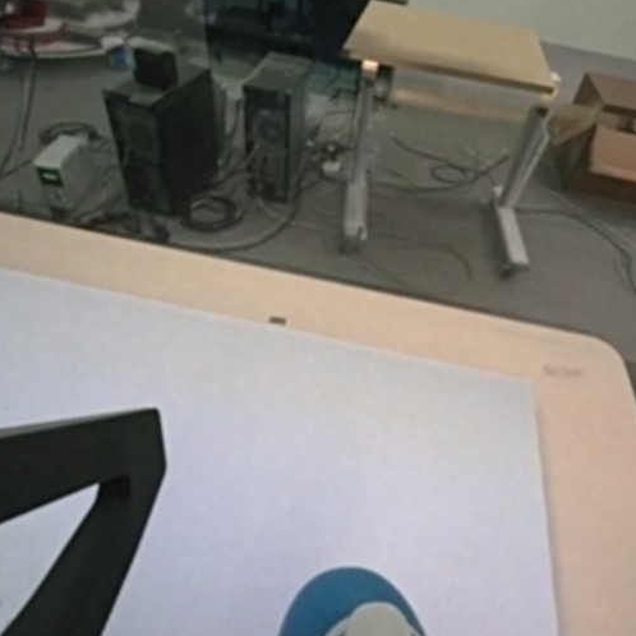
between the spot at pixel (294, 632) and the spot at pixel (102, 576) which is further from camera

the spot at pixel (294, 632)

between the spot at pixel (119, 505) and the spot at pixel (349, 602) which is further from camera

the spot at pixel (349, 602)

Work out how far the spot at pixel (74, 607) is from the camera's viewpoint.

approx. 6.9 centimeters

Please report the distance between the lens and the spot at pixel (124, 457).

approx. 8.1 centimeters

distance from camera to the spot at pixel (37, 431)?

approx. 6.1 centimeters

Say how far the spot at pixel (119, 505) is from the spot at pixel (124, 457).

approx. 0.8 centimeters

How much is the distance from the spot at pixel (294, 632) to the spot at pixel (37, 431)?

approx. 11.5 centimeters

